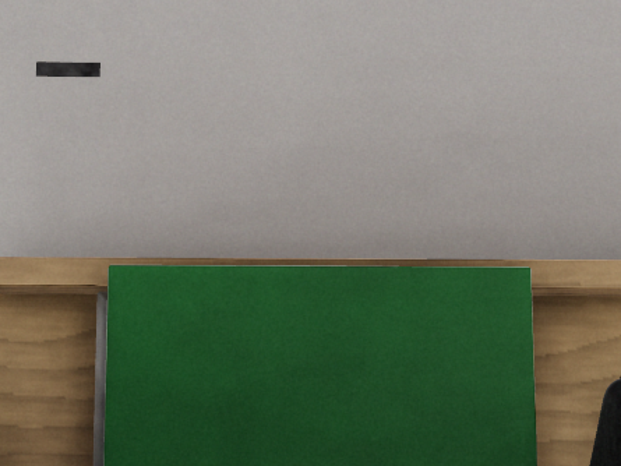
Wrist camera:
distance from camera to the surface at 550,465 (meters) = 0.146
lens-to-surface at 402,278 distance (meters) = 0.126
the surface at 42,360 distance from viewpoint (meters) = 0.145
the surface at 159,76 vs the surface at 510,384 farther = surface at 159,76
